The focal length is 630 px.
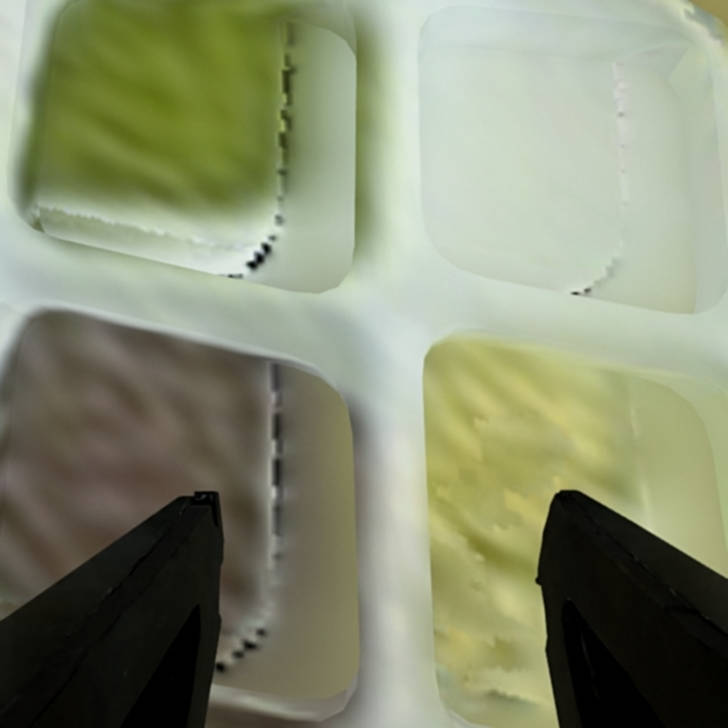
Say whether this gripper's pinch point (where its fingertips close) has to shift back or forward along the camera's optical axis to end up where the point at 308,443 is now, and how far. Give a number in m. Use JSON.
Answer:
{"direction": "forward", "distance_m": 0.039}

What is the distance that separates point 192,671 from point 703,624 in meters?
0.05

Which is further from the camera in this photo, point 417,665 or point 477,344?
point 477,344

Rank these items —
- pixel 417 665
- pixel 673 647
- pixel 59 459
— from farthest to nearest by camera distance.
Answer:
pixel 59 459, pixel 417 665, pixel 673 647

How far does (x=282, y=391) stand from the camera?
125 millimetres

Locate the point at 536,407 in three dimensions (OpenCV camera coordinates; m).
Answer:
(0.034, 0.008, 0.123)

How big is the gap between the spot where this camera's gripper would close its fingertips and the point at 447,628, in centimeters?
4.2

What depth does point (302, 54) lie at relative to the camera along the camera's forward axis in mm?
142

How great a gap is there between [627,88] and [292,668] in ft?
0.45

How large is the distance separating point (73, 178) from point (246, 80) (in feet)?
0.14

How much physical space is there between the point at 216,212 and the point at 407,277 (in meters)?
0.05

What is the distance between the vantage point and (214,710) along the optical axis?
0.10 m

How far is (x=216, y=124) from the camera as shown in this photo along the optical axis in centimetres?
13.8

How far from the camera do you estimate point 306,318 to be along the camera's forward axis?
0.12 m

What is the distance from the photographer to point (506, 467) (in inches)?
4.74

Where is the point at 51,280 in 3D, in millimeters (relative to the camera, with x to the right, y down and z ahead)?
(-59, -16, 118)

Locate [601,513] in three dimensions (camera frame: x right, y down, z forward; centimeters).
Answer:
(2.8, 1.7, 7.3)

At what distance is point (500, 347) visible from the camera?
125mm

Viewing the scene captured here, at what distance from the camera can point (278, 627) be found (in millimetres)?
115

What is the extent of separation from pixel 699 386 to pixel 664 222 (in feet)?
0.12

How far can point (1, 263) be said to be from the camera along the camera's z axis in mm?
119

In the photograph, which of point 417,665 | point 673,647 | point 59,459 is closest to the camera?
point 673,647

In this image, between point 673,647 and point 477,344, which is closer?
point 673,647

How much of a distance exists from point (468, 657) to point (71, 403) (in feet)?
0.30

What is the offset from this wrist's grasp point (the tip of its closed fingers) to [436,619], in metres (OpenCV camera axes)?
(0.011, 0.024, 0.031)

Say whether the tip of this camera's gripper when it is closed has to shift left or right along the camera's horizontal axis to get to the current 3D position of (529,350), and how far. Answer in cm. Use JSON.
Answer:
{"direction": "right", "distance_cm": 3.0}

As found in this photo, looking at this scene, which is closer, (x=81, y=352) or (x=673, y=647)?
(x=673, y=647)
